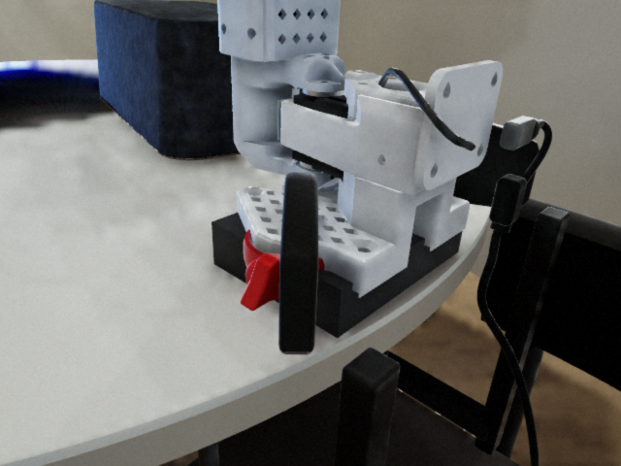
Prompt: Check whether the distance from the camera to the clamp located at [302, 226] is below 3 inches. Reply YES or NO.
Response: NO.

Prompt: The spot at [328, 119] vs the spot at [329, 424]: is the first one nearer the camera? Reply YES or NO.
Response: YES.

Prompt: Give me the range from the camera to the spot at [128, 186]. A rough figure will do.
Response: Roughly 13 inches.

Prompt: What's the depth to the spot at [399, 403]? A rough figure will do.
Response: Roughly 21 inches.

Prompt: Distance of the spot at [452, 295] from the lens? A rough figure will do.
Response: Roughly 60 inches.

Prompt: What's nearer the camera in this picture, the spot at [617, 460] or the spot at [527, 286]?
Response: The spot at [527, 286].

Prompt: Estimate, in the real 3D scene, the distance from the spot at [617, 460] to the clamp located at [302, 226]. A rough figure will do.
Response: Roughly 46 inches.

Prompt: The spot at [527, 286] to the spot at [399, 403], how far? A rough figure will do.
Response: Roughly 12 inches.

